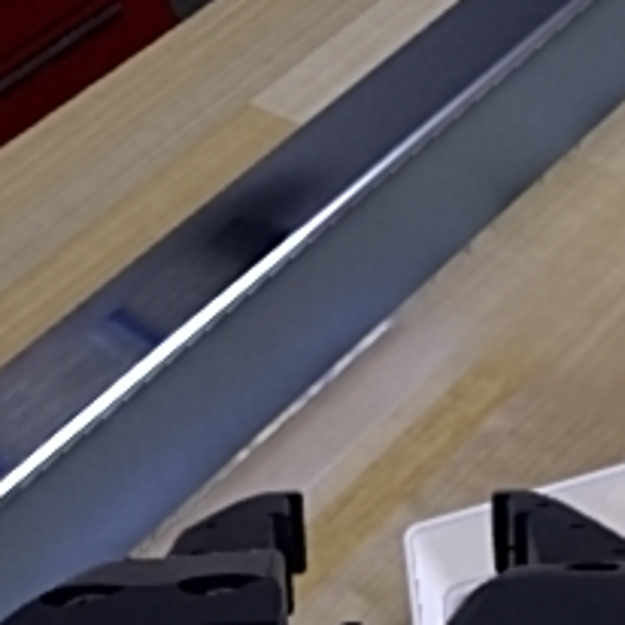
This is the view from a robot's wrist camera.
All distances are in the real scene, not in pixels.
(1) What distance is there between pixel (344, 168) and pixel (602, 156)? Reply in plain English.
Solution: distance from pixel (344, 168) to pixel (602, 156) is roughly 4.0 inches
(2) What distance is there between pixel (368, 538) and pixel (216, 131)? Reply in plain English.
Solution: distance from pixel (368, 538) to pixel (216, 131) is roughly 10.2 inches
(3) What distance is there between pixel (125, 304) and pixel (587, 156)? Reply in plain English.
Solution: distance from pixel (125, 304) to pixel (587, 156) is roughly 6.8 inches
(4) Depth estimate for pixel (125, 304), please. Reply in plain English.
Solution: From where the picture was taken, pixel (125, 304) is about 14.4 inches away.
